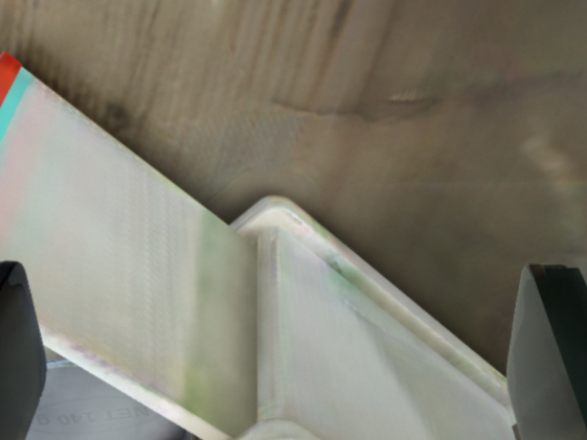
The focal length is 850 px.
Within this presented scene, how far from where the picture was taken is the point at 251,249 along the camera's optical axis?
0.285 metres

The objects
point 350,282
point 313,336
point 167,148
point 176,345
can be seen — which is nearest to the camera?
point 176,345

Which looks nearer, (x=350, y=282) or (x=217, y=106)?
(x=217, y=106)

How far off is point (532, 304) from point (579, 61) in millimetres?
180

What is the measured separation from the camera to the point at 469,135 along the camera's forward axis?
279mm

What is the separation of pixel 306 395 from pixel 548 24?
0.438 ft

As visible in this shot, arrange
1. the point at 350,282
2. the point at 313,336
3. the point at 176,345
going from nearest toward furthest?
1. the point at 176,345
2. the point at 313,336
3. the point at 350,282

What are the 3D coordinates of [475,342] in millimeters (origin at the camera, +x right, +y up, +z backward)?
(73, -49, -336)

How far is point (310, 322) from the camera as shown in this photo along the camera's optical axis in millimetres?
260

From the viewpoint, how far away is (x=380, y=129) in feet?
0.906

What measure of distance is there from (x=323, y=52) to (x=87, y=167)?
79 millimetres

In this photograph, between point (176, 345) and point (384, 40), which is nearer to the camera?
point (176, 345)

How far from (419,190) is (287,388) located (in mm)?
96

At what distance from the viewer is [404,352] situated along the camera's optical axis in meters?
0.300

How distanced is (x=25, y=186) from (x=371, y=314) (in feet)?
0.440

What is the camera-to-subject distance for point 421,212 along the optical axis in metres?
0.297

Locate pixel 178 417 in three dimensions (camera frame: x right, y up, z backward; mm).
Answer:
(-28, -49, -210)

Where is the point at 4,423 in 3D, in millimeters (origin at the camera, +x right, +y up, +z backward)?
(-36, -25, -106)

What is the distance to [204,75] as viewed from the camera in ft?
0.862

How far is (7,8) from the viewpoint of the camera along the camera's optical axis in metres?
0.248

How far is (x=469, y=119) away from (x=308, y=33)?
6.1 cm

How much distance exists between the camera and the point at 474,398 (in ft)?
1.064
